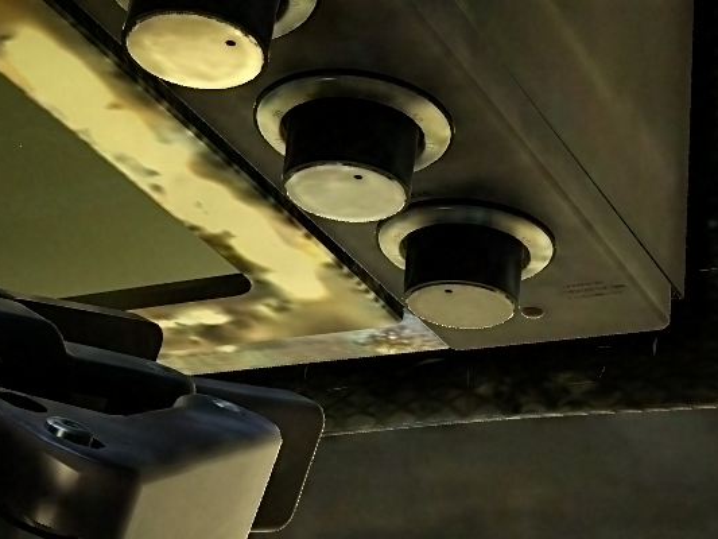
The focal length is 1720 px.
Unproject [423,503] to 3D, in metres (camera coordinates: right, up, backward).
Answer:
(0.020, -0.071, -0.523)

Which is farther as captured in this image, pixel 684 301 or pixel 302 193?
pixel 684 301

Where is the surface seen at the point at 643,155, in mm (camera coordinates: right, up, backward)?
(77, 31, -465)

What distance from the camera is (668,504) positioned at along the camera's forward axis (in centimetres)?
48.4

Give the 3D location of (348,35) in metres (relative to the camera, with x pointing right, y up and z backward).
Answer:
(-0.002, 0.049, -0.359)

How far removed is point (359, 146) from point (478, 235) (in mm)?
60

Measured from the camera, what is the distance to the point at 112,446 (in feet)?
0.60

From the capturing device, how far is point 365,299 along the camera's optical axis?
47.0 centimetres

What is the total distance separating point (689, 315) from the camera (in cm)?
50.5

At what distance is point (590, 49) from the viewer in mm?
438

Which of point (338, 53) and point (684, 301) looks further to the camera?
point (684, 301)

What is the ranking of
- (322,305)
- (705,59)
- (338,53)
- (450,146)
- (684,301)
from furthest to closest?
(705,59)
(684,301)
(322,305)
(450,146)
(338,53)

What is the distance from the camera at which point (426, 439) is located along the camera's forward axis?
532 millimetres

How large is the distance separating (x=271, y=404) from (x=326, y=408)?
290mm

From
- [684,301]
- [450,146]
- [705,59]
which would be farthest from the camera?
[705,59]

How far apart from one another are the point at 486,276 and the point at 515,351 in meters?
0.11

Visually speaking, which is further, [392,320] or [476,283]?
[392,320]

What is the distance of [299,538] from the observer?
0.54 metres

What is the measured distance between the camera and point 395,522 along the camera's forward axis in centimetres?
52.5

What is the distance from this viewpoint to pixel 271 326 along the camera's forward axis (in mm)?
494

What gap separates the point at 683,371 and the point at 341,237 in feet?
0.39

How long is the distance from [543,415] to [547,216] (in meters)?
0.11

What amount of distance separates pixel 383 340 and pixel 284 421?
0.24 m
